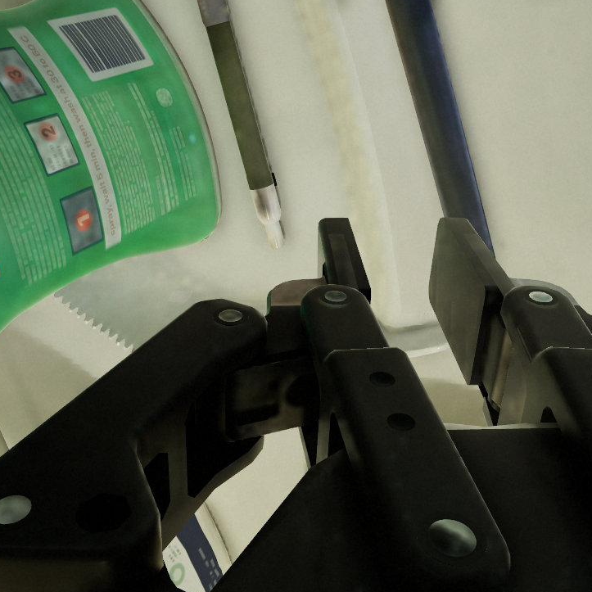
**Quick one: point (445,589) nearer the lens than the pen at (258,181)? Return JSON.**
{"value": true}

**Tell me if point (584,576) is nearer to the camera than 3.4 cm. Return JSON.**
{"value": false}

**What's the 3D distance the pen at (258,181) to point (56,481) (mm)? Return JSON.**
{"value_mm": 228}

